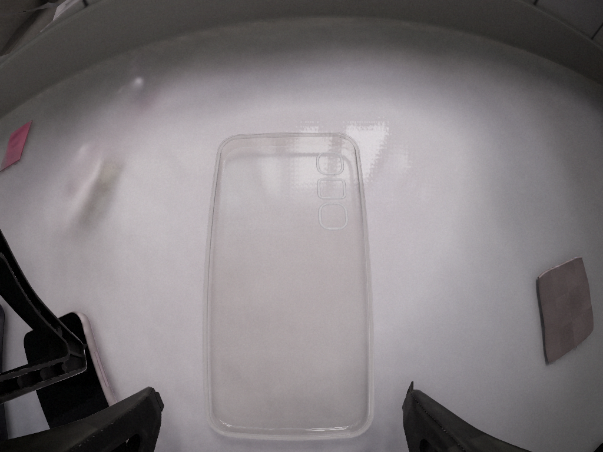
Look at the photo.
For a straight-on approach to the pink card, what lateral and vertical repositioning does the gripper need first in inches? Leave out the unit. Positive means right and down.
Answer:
-11.1, -5.1
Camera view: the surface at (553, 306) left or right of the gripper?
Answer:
right
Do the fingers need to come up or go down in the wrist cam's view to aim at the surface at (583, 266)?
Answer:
up
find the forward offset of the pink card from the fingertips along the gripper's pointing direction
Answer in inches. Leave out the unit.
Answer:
4.4
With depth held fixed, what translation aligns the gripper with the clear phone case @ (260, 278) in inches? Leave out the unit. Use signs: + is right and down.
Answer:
-0.4, -1.2
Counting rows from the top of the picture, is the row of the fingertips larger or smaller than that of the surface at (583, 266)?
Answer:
larger
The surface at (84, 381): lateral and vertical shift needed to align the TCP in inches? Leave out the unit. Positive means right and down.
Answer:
-4.3, +0.9
